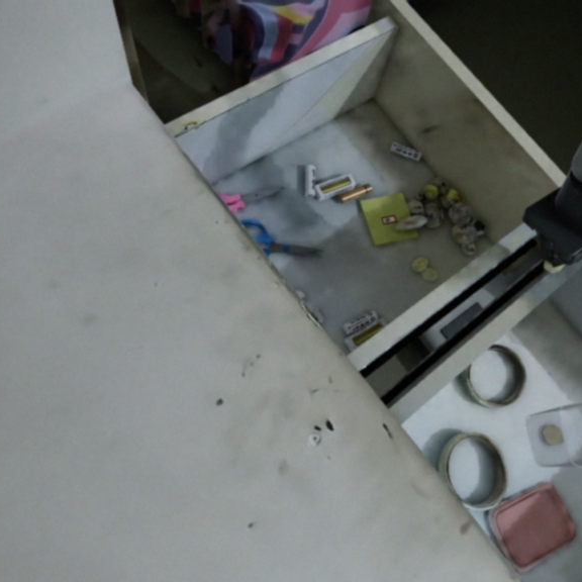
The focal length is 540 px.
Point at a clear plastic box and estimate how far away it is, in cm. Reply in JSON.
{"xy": [548, 432], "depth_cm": 69.2}
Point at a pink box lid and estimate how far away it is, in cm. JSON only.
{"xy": [527, 540], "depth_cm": 69.7}
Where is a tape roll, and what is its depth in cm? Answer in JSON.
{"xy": [494, 499], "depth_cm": 69.0}
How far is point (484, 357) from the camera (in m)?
0.774
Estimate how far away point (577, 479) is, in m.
0.739
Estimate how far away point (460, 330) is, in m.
0.684
